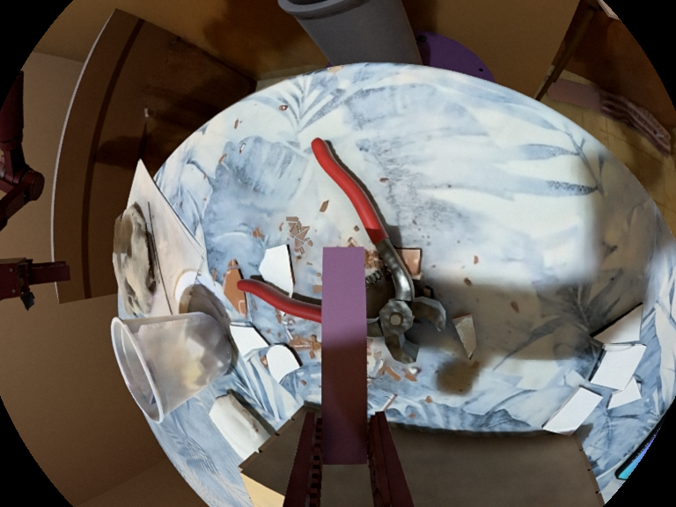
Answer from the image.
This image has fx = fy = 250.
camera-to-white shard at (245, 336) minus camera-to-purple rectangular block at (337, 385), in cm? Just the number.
15

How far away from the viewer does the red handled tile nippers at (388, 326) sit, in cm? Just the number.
17

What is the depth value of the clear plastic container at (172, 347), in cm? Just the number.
19

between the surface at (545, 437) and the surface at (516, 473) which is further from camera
surface at (545, 437)

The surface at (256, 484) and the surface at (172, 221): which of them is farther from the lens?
surface at (172, 221)

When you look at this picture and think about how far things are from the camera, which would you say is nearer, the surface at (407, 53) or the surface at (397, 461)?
surface at (397, 461)

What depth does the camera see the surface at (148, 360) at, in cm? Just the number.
16

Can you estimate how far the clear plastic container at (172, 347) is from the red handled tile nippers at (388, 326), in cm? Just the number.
19

